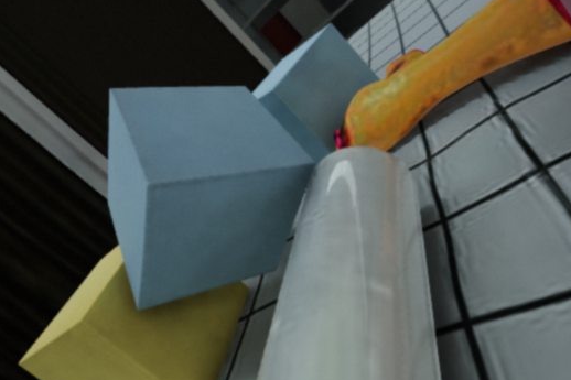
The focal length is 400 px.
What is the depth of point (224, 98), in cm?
19.6
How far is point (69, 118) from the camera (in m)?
0.71
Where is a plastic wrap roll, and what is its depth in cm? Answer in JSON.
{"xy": [352, 311], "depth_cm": 9.5}
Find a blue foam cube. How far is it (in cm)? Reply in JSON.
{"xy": [176, 185], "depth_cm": 13.7}
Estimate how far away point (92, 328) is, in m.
0.16
